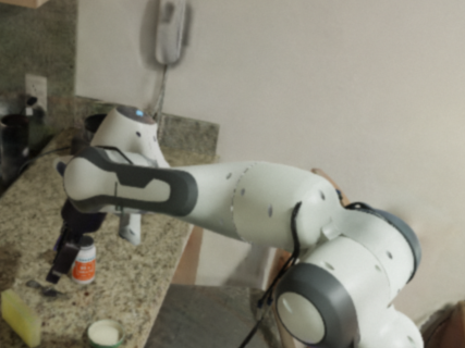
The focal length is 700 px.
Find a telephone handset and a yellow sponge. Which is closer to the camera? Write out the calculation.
Telephone handset: at (170, 21), depth ~ 191.7 cm
Yellow sponge: at (11, 305), depth ~ 139.9 cm
Depths: 139.9 < 191.7
Closer to the camera: yellow sponge
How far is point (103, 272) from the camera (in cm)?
161.5
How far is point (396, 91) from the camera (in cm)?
193.9
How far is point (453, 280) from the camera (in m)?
2.191
